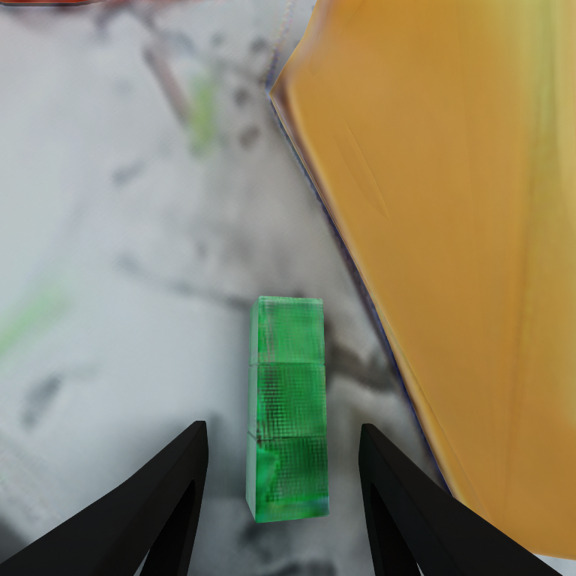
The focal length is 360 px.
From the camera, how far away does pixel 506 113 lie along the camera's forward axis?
0.076 m

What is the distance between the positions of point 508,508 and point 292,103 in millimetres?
149

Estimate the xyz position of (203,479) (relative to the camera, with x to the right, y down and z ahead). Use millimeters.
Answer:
(-23, 53, 99)

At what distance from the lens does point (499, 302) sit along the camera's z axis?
89 millimetres

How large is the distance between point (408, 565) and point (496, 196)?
0.278ft

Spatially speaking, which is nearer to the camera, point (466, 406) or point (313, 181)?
point (466, 406)

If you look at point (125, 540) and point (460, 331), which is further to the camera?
point (460, 331)

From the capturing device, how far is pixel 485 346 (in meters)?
0.097

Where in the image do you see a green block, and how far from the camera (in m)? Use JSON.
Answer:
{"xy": [299, 469], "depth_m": 0.098}

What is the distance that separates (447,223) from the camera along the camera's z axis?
97mm

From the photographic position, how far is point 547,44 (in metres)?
0.066

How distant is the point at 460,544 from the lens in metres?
0.053

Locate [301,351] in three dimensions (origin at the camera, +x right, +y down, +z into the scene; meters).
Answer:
(0.004, 0.019, 0.106)

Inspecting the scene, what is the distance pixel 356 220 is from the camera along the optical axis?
4.88 inches

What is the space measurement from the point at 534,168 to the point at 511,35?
0.086 ft

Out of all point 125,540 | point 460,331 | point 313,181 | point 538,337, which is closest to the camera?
point 125,540

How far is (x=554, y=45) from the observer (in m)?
0.065
